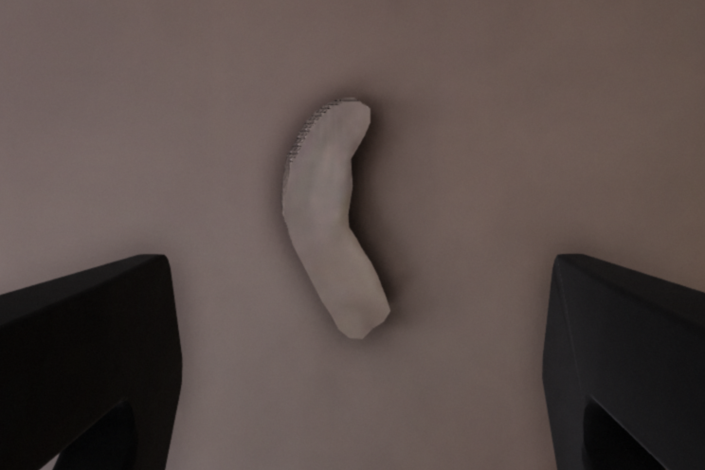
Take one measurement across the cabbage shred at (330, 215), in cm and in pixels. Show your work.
True size: about 2.8 cm
Opposite edges: (320, 108), (342, 332)
Size in pixels = sqrt((342 - 320)^2 + (332 - 108)^2) = 225 px
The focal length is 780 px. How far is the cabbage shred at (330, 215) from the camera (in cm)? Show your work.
Distance from the camera = focal length * true size / size in pixels = 780 * 2.8 / 225 = 9.7 cm
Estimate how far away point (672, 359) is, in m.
0.045
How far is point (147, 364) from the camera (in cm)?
6.6
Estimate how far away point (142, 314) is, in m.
0.065
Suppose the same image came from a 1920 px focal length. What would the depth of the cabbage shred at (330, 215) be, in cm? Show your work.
Distance from the camera = focal length * true size / size in pixels = 1920 * 2.8 / 225 = 23.9 cm
